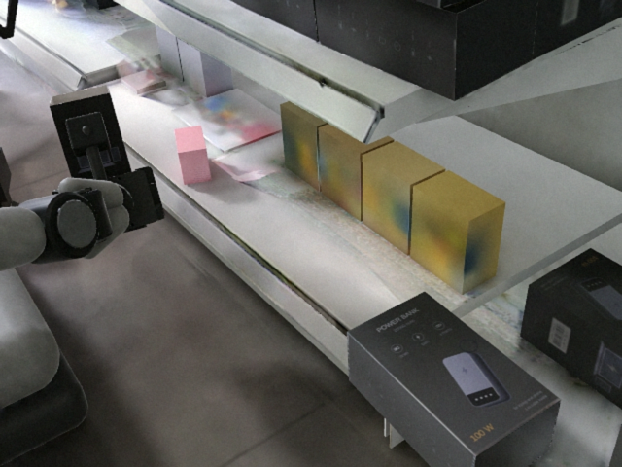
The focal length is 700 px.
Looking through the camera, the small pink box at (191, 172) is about 105 cm away.
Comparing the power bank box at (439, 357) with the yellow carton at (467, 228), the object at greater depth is the yellow carton.
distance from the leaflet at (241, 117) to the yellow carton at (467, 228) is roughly 57 cm
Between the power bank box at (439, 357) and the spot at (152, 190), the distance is 42 cm.
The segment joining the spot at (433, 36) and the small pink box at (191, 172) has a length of 56 cm.
